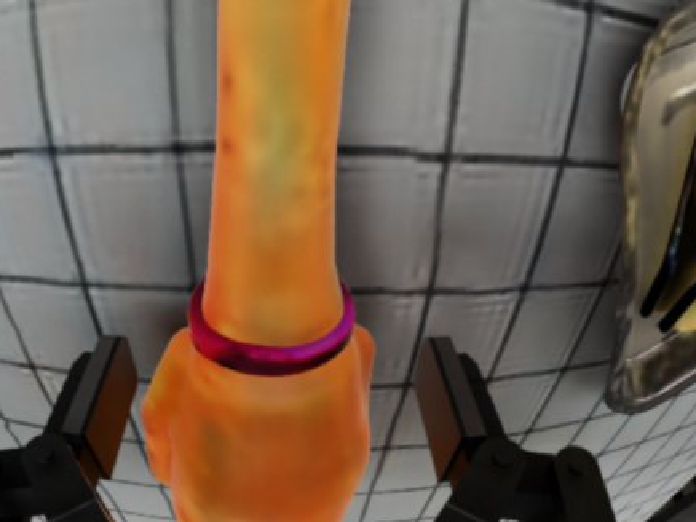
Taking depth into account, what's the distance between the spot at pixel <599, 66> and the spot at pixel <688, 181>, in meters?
0.056

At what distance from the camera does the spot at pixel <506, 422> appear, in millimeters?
206

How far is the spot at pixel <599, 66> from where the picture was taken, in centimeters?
11.3

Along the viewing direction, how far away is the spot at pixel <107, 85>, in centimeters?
10.0

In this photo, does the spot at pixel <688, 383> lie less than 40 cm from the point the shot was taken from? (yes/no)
Yes

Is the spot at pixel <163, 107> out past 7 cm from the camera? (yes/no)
Yes

